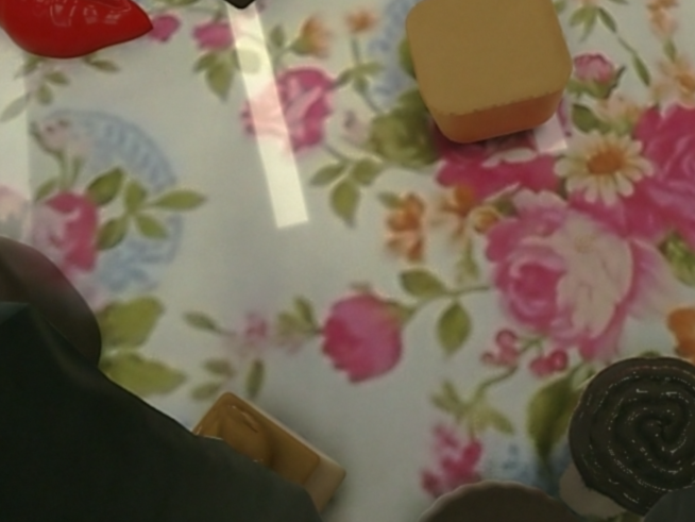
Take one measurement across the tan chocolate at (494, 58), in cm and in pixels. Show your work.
Physical size ~ 2.7 cm
Endpoints: (416, 77), (566, 42)
Size in the image = sqrt((566 - 416)**2 + (77 - 42)**2) = 154 px
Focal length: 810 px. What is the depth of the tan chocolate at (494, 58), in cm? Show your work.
Depth = focal length * physical size / size in the image = 810 * 2.7 / 154 = 14.2 cm
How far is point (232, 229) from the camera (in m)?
0.148
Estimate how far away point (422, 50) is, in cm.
14.6
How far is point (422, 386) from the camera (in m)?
0.136
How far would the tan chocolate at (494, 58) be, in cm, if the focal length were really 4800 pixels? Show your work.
Depth = focal length * physical size / size in the image = 4800 * 2.7 / 154 = 84.2 cm
